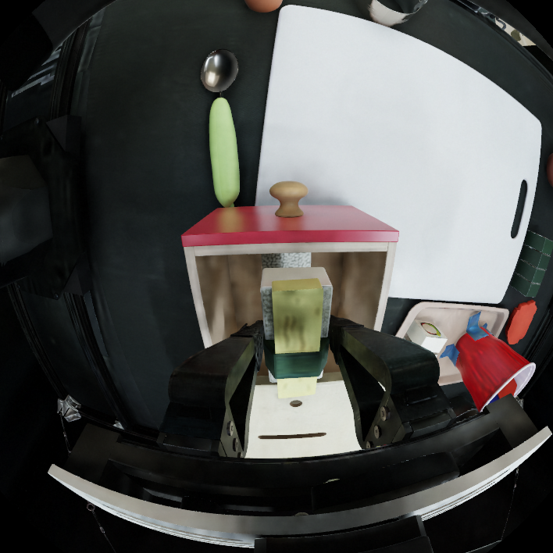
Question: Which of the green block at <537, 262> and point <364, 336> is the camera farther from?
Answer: The green block at <537, 262>.

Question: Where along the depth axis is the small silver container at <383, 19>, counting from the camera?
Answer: Approx. 11.3 centimetres.

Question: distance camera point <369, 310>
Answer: Approx. 15.2 centimetres.

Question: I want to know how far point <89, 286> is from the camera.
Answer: Approx. 21.4 centimetres.

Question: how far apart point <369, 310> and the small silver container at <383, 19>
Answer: Approx. 25.6 centimetres.

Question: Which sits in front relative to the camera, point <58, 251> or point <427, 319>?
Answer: Point <58, 251>.

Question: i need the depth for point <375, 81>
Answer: Approx. 15.0 centimetres.

